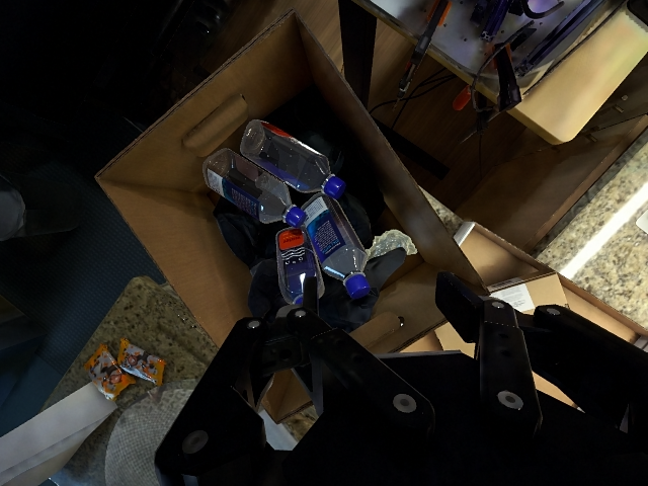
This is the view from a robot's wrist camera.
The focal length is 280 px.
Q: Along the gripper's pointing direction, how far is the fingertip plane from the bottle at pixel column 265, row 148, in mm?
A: 290 millimeters.
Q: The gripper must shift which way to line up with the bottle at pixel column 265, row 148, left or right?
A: Left.
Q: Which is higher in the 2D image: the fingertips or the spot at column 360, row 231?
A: The spot at column 360, row 231.
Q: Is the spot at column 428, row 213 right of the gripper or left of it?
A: Right.
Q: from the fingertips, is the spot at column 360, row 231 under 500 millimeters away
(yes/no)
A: Yes.
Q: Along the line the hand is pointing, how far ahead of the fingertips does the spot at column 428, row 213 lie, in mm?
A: 165 millimeters.
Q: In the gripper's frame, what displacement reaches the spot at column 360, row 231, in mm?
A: Right 32 millimeters, down 37 millimeters and forward 268 millimeters.
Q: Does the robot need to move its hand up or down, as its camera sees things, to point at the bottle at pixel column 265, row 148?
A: Up.
